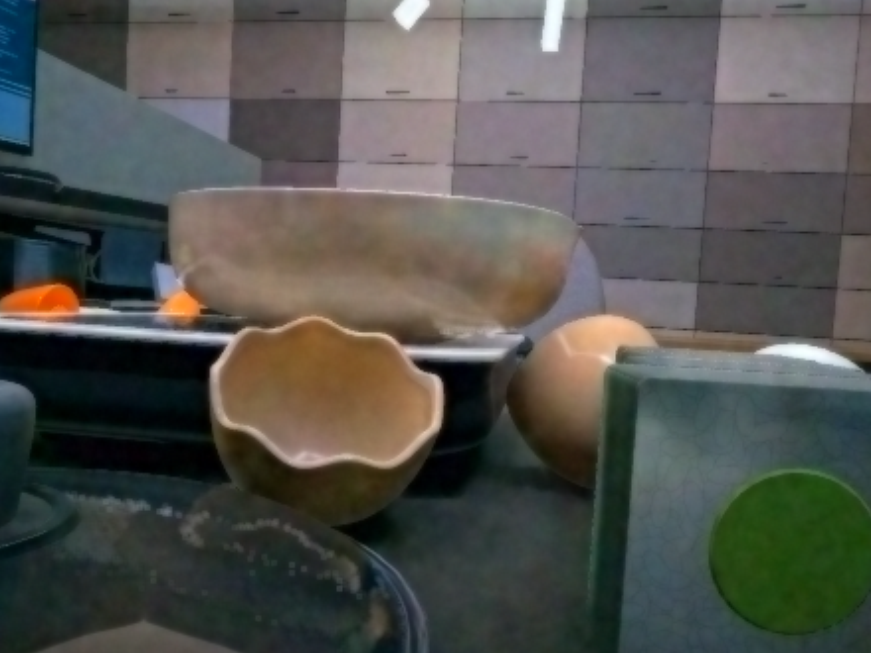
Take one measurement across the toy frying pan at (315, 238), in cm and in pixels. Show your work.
Real size ~ 10.1 cm
Opposite edges: (170, 250), (567, 273)
Apparent size = sqrt((567 - 170)**2 + (273 - 250)**2) = 398 px
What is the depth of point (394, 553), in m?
0.133
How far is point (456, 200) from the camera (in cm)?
17.2
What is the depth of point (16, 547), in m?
0.078
